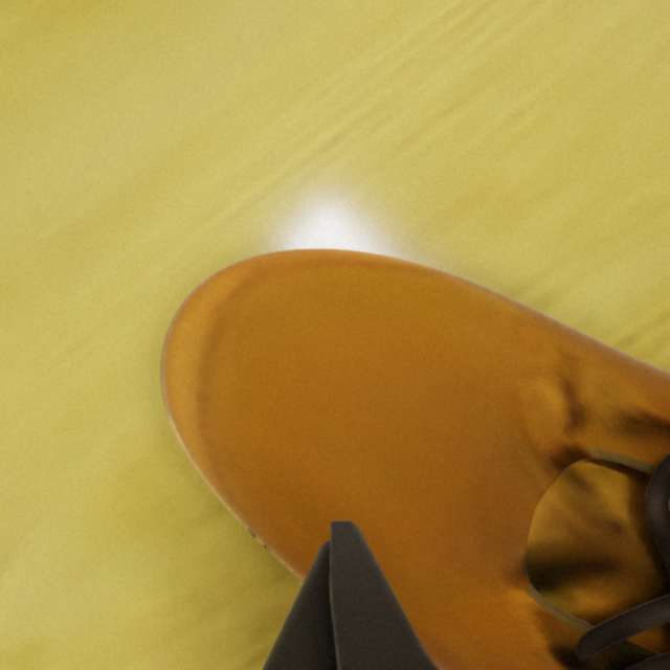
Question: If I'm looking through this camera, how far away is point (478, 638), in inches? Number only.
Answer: 7

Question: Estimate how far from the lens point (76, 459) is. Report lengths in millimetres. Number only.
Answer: 227

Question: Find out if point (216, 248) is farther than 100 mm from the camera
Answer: Yes.

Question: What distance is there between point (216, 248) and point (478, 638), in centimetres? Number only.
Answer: 13

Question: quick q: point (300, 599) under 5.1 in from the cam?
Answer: Yes.

